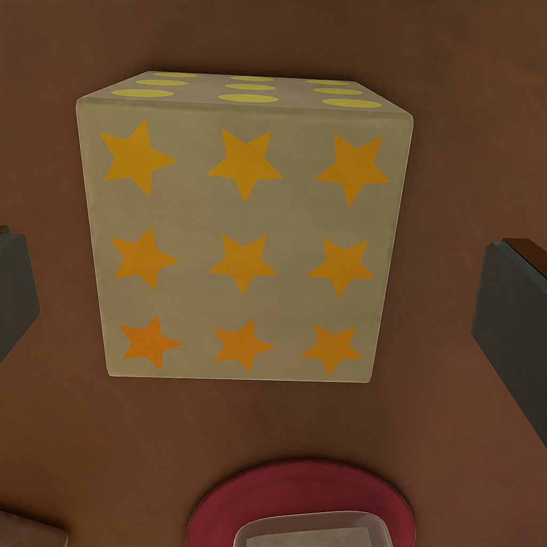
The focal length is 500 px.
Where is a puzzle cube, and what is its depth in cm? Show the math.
Pixel: (291, 215)
Endpoints: (89, 222), (395, 230)
Span in the image = √((395 − 89)² + (230 − 222)²) = 306 px
Physical span ≈ 5.2 cm
Depth = focal length × physical span ÷ span in the image = 500 × 5.2 ÷ 306 = 8.5 cm
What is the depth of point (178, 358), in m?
0.10
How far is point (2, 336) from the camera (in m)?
0.07
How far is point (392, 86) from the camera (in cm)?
12.6
